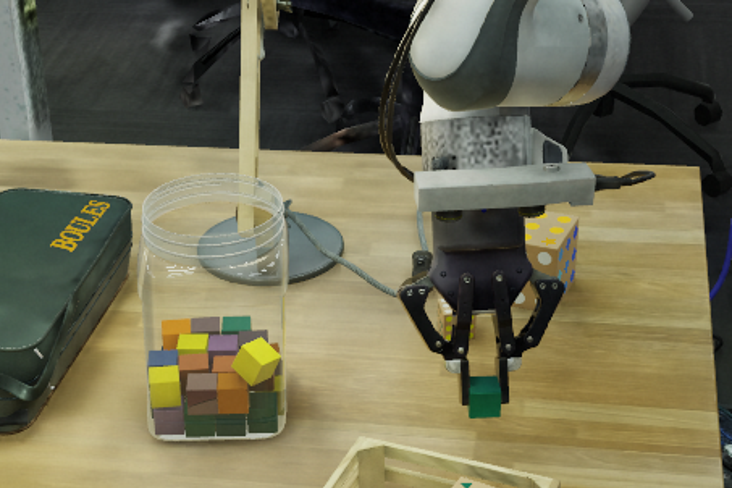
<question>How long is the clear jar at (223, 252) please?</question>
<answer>about 0.22 metres</answer>
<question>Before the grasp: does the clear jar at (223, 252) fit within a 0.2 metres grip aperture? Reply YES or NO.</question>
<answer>YES</answer>
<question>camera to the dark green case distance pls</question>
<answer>about 1.42 metres</answer>
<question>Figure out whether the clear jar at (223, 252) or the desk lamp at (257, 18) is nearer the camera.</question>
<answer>the clear jar</answer>
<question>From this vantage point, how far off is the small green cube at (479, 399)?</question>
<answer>about 1.32 metres</answer>
